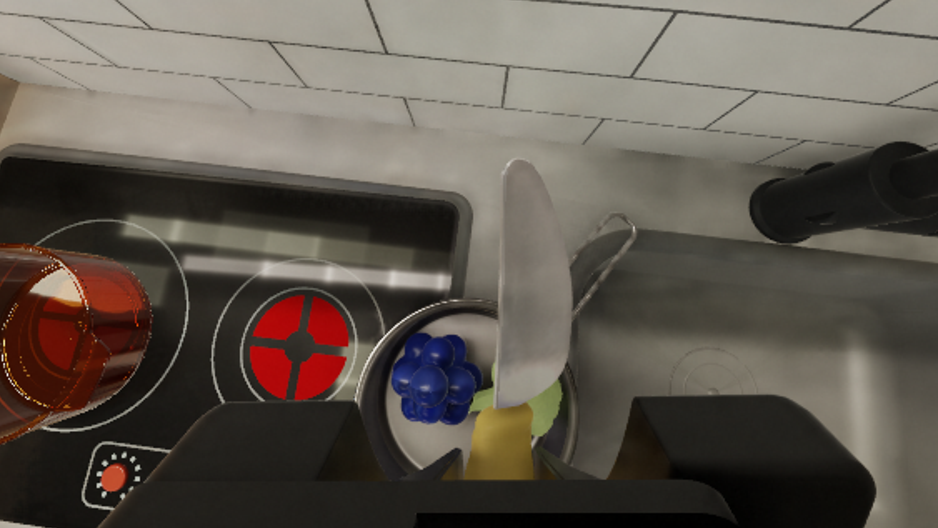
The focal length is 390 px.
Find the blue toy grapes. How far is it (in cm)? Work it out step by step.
Position in the image: (440, 362)
Endpoints: (391, 378), (482, 378)
Size in the image = 482 − 391 = 91 px
True size ≈ 4.4 cm
Distance = focal length × true size ÷ size in the image = 390 × 4.4 ÷ 91 = 18.9 cm
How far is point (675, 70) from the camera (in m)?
0.147
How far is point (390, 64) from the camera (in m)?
0.166
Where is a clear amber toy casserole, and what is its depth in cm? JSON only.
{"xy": [64, 328], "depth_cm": 20.1}
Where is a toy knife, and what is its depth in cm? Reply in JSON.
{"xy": [543, 310], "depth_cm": 11.5}
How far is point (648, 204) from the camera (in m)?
0.219
